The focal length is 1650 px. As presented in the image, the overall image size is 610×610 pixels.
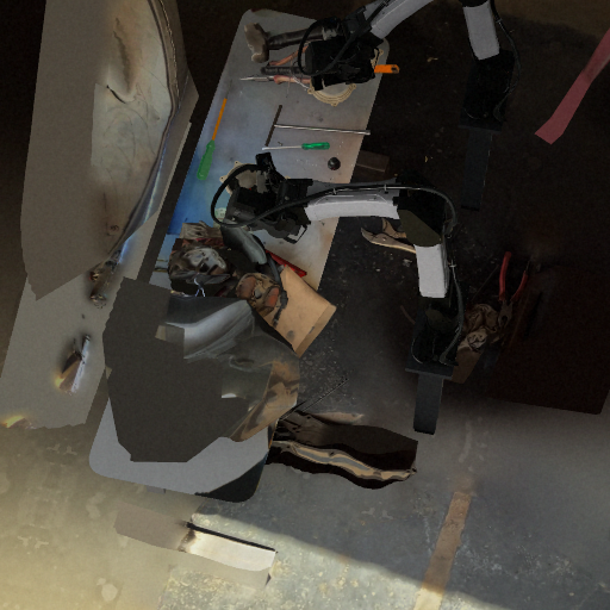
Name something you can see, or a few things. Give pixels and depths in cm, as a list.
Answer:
- black handled hammer (271,42): 369.8 cm
- dark brown slab (548,372): 373.8 cm

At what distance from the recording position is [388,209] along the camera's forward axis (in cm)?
297.4

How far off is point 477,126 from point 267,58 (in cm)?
50.2

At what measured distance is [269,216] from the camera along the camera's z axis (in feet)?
10.048

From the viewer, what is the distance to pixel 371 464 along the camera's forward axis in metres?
3.546

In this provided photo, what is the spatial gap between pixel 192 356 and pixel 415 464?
641 millimetres

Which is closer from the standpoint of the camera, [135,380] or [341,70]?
[135,380]

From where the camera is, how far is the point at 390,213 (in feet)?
9.800

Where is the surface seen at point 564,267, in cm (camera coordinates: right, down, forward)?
(61.3, -8.9, 389.5)

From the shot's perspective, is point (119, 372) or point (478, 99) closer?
point (119, 372)

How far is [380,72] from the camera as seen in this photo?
3.697 meters

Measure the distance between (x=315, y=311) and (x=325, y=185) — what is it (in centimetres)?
40.2

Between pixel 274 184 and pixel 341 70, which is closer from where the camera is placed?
pixel 274 184

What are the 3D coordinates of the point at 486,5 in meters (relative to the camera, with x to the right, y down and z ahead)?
(0.371, -0.612, 3.361)

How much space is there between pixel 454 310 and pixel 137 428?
2.214ft

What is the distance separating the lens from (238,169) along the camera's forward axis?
3.124m

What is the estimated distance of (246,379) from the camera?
3126 millimetres

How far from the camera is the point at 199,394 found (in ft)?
10.183
